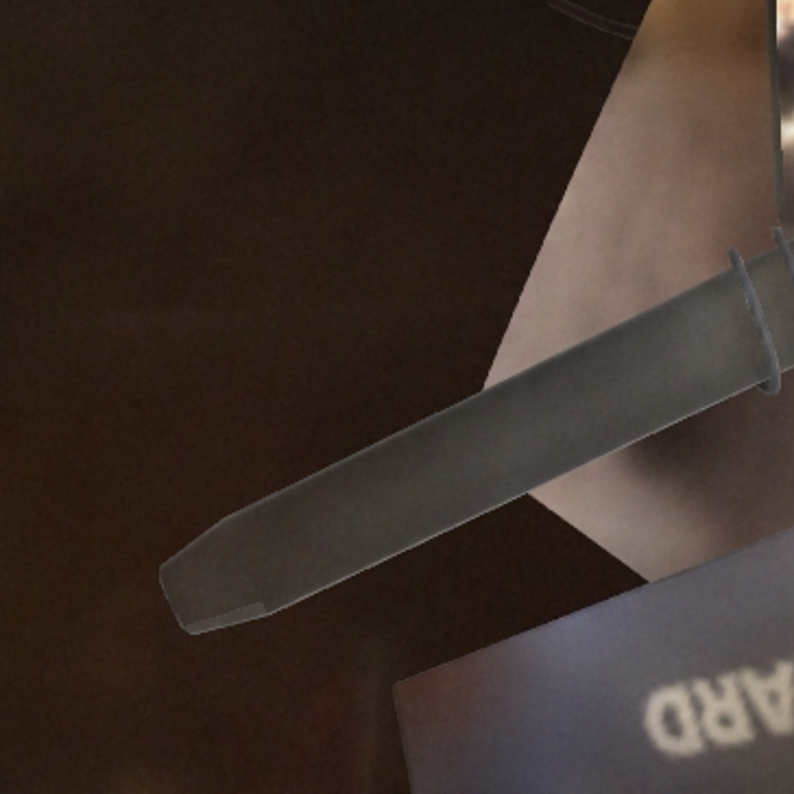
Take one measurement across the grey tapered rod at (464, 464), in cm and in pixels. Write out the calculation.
Physical size ~ 1.7 cm
Endpoints: (439, 412), (487, 512)
Size in the image = sqrt((487 - 439)**2 + (512 - 412)**2) = 111 px
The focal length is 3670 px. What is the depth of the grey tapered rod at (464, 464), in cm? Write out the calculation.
Depth = focal length * physical size / size in the image = 3670 * 1.7 / 111 = 56.2 cm
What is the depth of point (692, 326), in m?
0.548
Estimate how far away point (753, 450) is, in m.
0.606
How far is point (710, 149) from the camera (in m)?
0.616
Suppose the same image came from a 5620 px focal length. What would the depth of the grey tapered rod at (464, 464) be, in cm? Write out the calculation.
Depth = focal length * physical size / size in the image = 5620 * 1.7 / 111 = 86.1 cm
